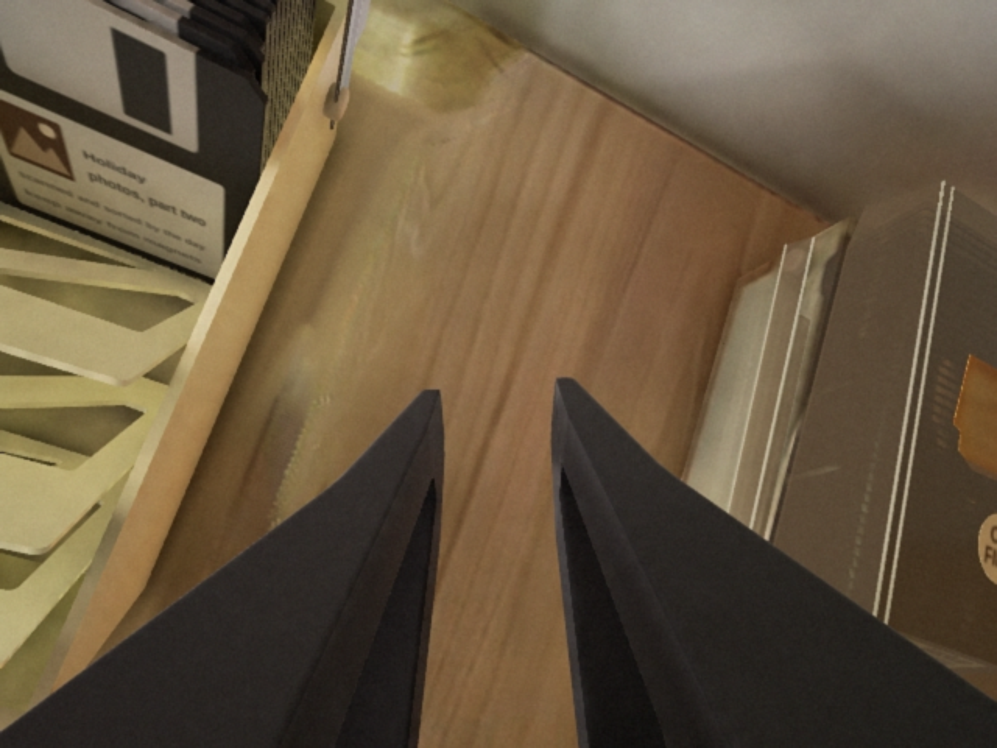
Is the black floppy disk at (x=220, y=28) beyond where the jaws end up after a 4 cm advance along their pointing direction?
yes
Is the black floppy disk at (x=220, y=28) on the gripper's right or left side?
left
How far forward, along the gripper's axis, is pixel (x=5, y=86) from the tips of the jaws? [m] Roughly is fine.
0.10 m
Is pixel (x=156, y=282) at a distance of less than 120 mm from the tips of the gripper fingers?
no
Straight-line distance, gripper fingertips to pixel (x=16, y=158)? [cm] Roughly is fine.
20 cm
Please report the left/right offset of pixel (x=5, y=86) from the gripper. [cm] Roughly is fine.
14 cm to the left
